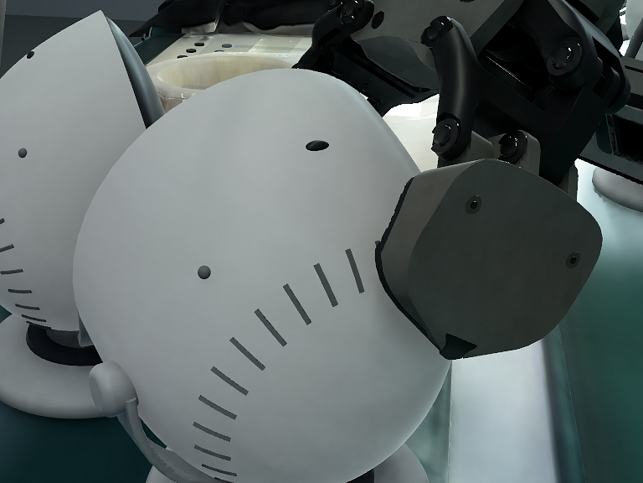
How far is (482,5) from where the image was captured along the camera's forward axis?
0.728 ft

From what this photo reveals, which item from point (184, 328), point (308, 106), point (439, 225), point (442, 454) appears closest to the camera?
point (439, 225)

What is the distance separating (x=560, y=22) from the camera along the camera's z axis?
209 millimetres

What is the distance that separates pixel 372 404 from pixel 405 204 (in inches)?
2.31

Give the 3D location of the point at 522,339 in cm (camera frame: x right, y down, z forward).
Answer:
(5.2, 2.5, 22.6)

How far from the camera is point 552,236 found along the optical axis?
216mm

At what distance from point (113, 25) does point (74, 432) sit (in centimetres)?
15.2

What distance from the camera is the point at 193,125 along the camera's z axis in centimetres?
23.0

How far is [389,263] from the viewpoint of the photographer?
0.659 ft

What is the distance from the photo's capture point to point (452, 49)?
0.711 feet

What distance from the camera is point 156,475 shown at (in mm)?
293

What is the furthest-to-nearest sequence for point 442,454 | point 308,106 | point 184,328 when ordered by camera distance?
1. point 442,454
2. point 308,106
3. point 184,328

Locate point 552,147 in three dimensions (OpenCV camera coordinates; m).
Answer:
(0.055, -0.022, 0.209)

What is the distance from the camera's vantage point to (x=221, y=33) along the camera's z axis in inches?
38.17

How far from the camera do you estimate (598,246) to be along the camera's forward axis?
0.741 ft

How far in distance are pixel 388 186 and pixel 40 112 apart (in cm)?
13.0

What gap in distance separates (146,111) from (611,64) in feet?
0.501

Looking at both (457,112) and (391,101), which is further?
(391,101)

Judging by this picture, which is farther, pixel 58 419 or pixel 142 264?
pixel 58 419

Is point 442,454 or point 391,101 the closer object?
point 391,101

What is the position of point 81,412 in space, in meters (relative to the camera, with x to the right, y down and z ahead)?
(-0.092, 0.065, 0.330)

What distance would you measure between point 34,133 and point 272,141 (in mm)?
106

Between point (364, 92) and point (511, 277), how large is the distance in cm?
10.0
